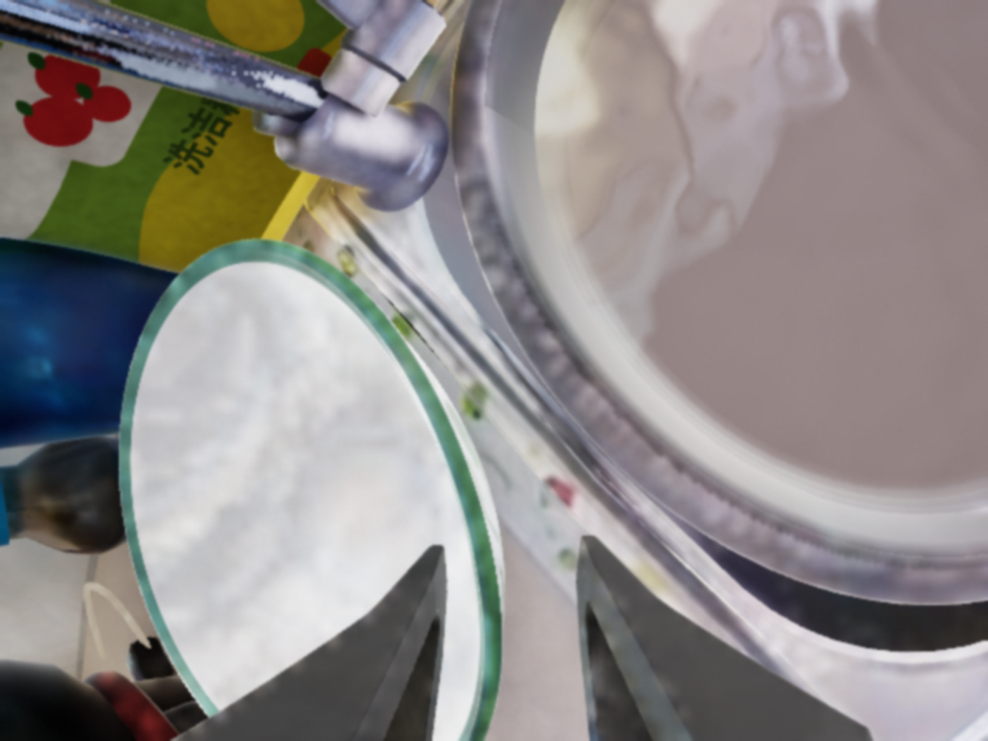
For the tool tip to get to the silver tap at pixel column 383, row 155, move it 0.046 m left, 0.087 m up and 0.103 m forward.
The forward offset of point column 81, row 309 from the gripper's fingertips along the gripper's pointing direction is 0.072 m.
Aligning the TCP with point column 561, row 385 requires a shift to the right.
